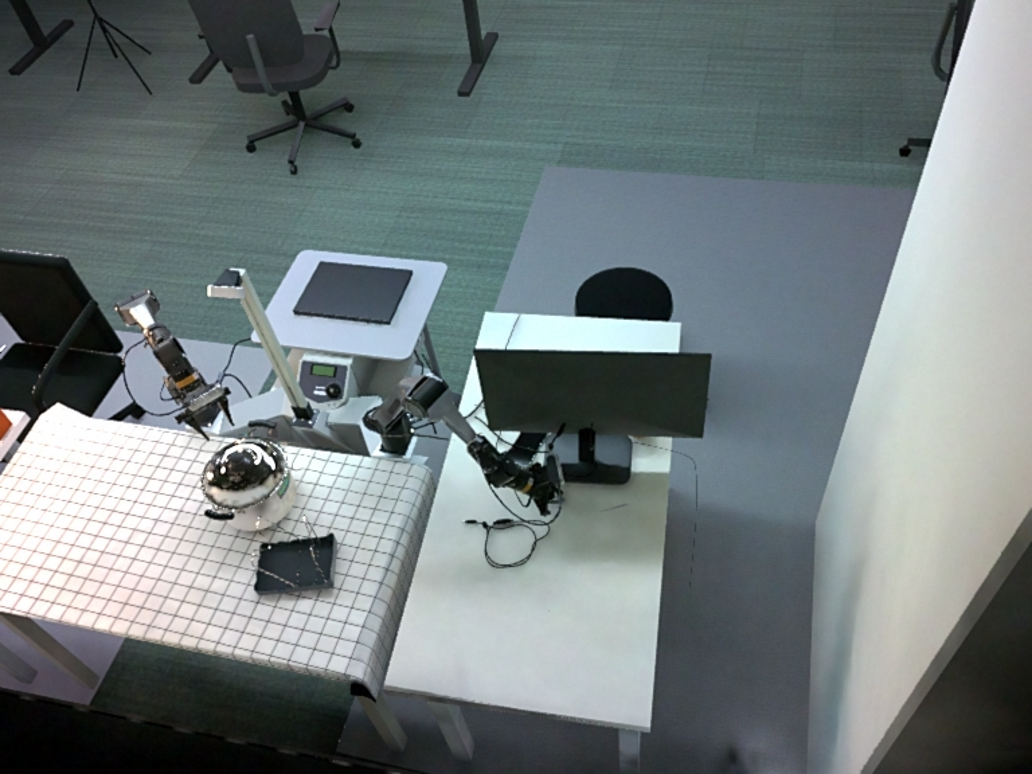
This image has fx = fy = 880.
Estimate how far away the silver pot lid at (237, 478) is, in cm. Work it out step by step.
Physical size ≈ 20.9 cm
Edges: (213, 503), (273, 443)
Apparent size = √((273 - 213)² + (503 - 443)²) = 85 px
Depth = focal length · physical size / apparent size = 880 · 20.9 / 85 = 216.4 cm
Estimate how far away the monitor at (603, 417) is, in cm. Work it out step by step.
Physical size ≈ 55.0 cm
Edges: (486, 415), (705, 419)
Apparent size = √((705 - 486)² + (419 - 415)²) = 219 px
Depth = focal length · physical size / apparent size = 880 · 55.0 / 219 = 221.0 cm
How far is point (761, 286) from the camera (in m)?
3.716
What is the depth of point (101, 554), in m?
2.287
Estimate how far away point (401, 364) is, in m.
2.713
